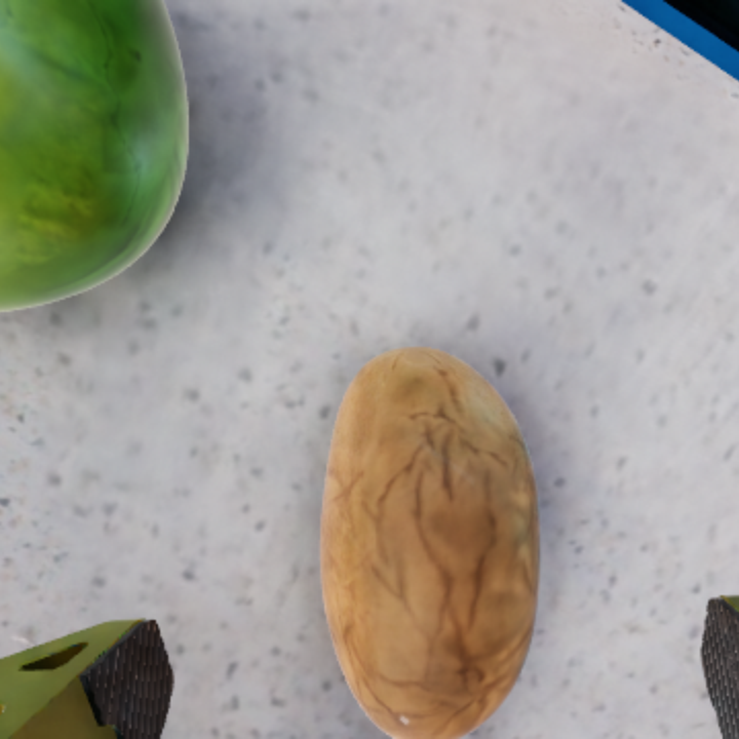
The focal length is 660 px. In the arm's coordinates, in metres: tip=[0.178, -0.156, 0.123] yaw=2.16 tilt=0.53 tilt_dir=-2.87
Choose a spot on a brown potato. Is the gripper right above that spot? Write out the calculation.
Brown potato: pixel (436, 532)
Going straight down, the gripper lands at: (398, 565)
Error right in the picture ≈ 0.008 m
Error up in the picture ≈ 0.007 m
Picture right, in the arm's axes = (cos(yaw), sin(yaw)) = (cos(2.16), sin(2.16)) = (-0.556, 0.831)
Picture up, in the arm's axes = (-sin(yaw), cos(yaw)) = (-0.831, -0.556)
Move = error right * picture right + error up * picture up = 0.008 * (-0.556, 0.831) + 0.007 * (-0.831, -0.556) = (-0.010, 0.003) m
Target = tip + move = (0.178, -0.156) + (-0.010, 0.003) = (0.168, -0.153) m
Distance to move = sqrt((-0.010)^2 + 0.003^2) = 0.010 m
Lined up (within 0.02 m)? 0.010 < 0.02, so yes
